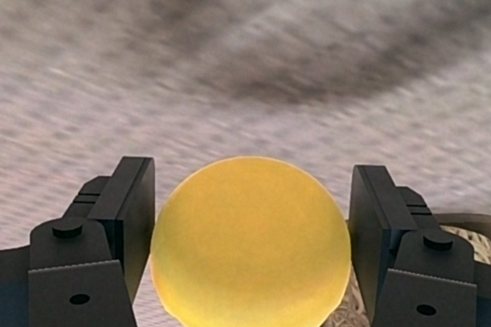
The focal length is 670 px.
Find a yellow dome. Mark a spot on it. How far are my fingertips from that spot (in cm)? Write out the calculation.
Where the fingertips would meet: at (252, 207), depth: about 15.4 cm
Yellow dome: at (224, 228), depth: about 14.5 cm
Forward = object depth - fingertip depth = 14.5 - 15.4 = -0.9 cm
Right of the fingertips: about -0.6 cm
Down from the fingertips: about 0.3 cm
Distance = sqrt(forward^2 + right^2 + down^2) = sqrt((-0.9)^2 + (-0.6)^2 + 0.3^2) = 1.1 cm
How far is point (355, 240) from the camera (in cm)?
15.0
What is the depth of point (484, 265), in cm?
11.7
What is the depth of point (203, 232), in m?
0.145
